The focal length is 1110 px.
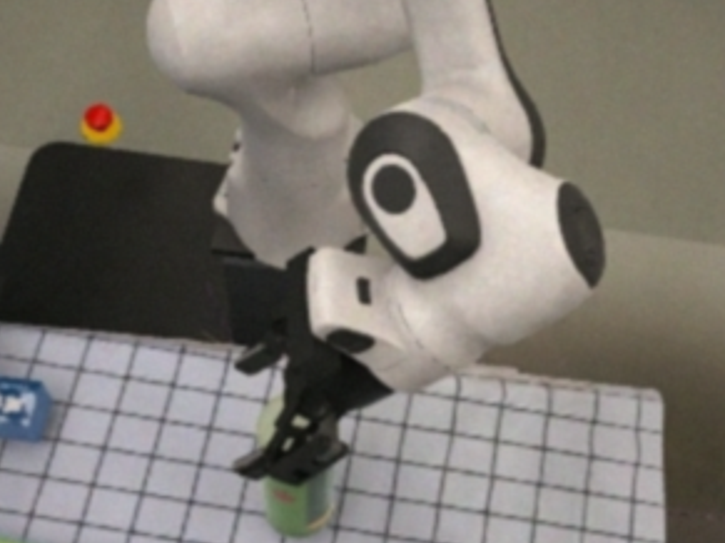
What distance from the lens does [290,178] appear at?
111.0 cm

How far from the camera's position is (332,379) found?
79.5 centimetres

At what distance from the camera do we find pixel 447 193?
69.4cm

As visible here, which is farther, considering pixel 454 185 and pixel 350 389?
pixel 350 389

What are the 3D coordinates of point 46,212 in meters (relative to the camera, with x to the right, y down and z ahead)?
(-0.537, -0.100, 1.916)

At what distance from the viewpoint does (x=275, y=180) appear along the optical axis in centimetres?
112.0

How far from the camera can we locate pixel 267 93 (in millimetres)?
978

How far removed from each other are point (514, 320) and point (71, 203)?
53.57 inches

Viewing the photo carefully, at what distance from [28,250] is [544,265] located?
1366 millimetres

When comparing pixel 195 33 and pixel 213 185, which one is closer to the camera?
pixel 195 33

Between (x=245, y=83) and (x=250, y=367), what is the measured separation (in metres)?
0.24

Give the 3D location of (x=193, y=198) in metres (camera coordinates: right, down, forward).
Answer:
(-0.294, -0.128, 1.945)

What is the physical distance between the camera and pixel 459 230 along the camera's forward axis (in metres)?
0.70

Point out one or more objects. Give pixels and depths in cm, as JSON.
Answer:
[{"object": "blue box", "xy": [26, 399], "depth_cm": 109.7}]

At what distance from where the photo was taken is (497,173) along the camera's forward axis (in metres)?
0.70

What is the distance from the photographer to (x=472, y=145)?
70.5cm

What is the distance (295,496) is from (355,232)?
364mm

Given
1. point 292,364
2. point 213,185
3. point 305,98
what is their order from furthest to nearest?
point 213,185, point 305,98, point 292,364
